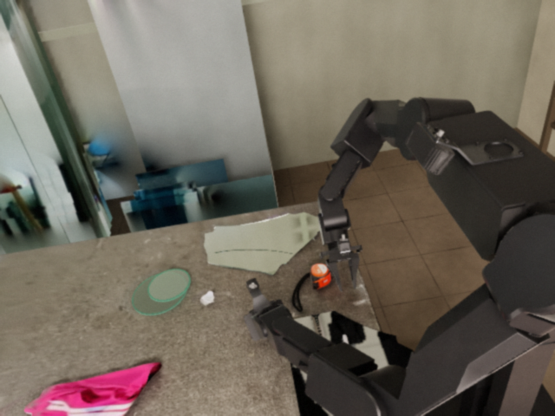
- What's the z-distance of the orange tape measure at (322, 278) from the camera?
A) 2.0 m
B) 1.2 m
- B
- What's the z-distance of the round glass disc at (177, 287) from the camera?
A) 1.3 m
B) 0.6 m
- A
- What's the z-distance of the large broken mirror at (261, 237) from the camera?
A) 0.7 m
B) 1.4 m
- B
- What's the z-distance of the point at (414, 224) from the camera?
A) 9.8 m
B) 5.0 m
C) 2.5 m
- C
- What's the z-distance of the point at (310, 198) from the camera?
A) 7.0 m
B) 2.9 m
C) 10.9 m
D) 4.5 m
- B
